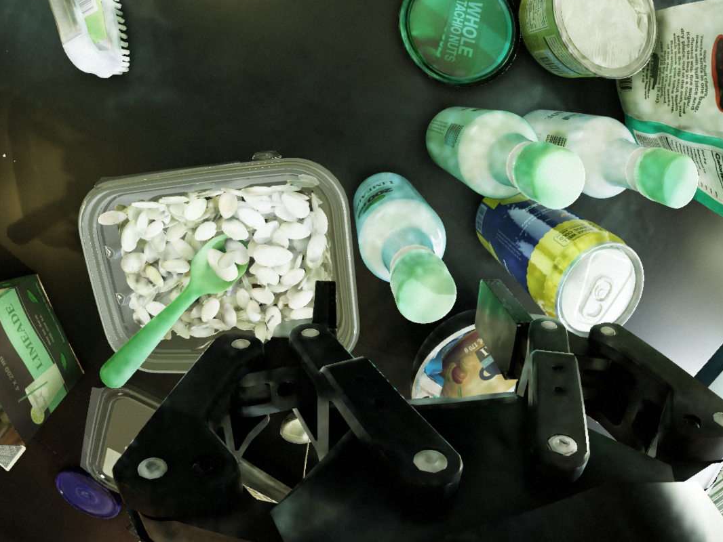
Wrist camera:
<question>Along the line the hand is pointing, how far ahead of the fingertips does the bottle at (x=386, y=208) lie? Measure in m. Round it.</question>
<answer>About 0.07 meters.</answer>
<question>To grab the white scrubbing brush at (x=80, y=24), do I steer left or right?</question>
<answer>From what I can see, left.</answer>
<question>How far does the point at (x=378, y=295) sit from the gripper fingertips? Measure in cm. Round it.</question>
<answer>The fingertips are 19 centimeters from the point at (x=378, y=295).</answer>
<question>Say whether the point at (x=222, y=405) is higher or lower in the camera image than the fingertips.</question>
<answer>The point at (x=222, y=405) is lower in the camera image.</answer>
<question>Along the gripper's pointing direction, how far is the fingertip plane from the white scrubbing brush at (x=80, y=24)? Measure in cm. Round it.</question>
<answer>11 centimeters in the pointing direction.</answer>
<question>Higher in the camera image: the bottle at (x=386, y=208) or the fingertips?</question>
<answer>The bottle at (x=386, y=208) is higher in the camera image.</answer>
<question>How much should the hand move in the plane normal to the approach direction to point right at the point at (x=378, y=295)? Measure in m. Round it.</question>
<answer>To line the gripper up with the point at (x=378, y=295) in its own frame, it should move 0.01 meters to the right and 0.08 meters down.</answer>
